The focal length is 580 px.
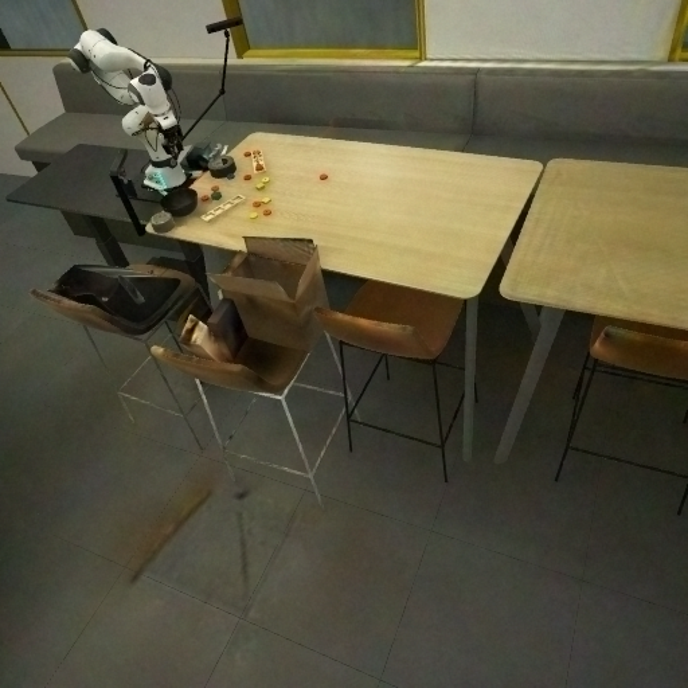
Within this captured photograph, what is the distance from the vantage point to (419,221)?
7.410 ft

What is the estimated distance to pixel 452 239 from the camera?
2146 mm

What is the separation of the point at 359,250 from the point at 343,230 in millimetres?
158

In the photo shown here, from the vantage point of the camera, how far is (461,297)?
75.71 inches

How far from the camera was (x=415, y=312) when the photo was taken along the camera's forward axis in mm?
2291

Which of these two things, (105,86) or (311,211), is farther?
(105,86)

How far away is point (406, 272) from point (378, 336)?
0.272 meters

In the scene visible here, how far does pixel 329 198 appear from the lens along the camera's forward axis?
2.474 metres

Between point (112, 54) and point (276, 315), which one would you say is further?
point (112, 54)

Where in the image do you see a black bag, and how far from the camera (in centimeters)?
[129,297], 238.1 centimeters

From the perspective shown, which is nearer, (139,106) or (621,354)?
(621,354)

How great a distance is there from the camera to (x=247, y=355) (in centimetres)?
226.7

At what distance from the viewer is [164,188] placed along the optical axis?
111.80 inches

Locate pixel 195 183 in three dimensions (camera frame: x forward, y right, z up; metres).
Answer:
(2.750, -0.709, 0.766)

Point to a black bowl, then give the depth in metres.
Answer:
(188, 196), 2.612 metres

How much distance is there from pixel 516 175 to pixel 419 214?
460mm

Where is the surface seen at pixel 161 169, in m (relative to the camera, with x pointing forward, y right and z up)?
(2.788, -0.881, 0.842)

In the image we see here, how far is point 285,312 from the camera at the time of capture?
2.086 m

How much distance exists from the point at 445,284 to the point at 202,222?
1.140m

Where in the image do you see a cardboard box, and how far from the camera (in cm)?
(276,315), 212.7 cm

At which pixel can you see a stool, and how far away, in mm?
(401, 331), 1883 mm
